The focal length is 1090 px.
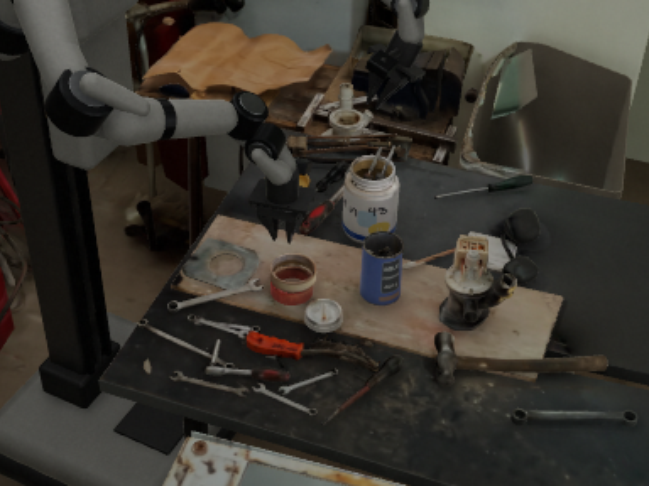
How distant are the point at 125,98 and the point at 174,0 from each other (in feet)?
5.215

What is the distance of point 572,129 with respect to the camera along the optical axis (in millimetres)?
2737

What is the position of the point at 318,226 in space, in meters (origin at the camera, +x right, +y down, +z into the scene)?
(-0.012, -0.031, 2.134)

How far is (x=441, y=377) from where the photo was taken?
1.810 m

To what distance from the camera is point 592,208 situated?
86.73 inches

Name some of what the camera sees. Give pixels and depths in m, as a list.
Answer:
- white jar (367,211): 2.038 m
- brown paper sheet (259,66): 2.678 m
- hammer (592,363): 1.833 m
- tape roll (303,287): 1.935 m

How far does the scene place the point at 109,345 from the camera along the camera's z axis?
2.548 metres

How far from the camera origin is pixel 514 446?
68.31 inches

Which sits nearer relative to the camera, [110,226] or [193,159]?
[193,159]

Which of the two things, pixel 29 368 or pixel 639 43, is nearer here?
pixel 639 43

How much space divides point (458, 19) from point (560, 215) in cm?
77.0

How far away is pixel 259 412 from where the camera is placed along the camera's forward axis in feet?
5.819

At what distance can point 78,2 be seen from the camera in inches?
70.01

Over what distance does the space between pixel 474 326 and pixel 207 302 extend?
0.479m

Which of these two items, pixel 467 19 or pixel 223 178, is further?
pixel 223 178

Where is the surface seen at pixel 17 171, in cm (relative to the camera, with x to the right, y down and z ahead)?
(-61.2, -14.3, 217.6)

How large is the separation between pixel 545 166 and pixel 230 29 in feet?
2.947

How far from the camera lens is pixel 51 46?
1.581m
